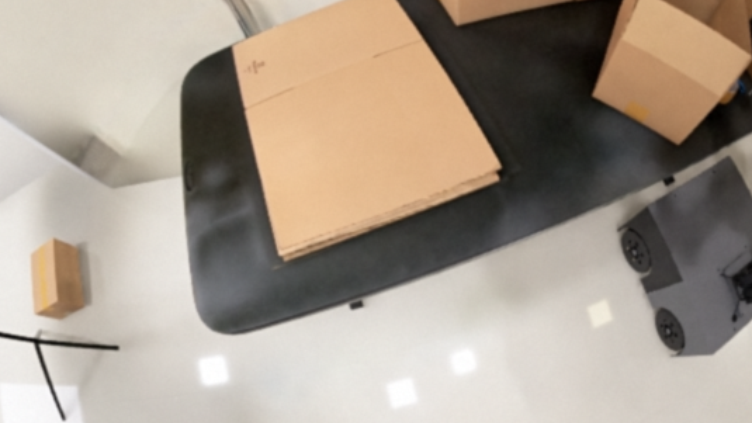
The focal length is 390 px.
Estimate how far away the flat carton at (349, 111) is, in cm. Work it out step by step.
Physical size ≈ 44.0 cm
Edges: (253, 148), (446, 75)
Size in the image = √((446 − 253)² + (148 − 75)²) = 206 px
Distance = focal length × physical size ÷ size in the image = 390 × 44.0 ÷ 206 = 83.3 cm
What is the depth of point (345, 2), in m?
0.928
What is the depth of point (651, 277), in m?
1.133
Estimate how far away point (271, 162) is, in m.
0.782
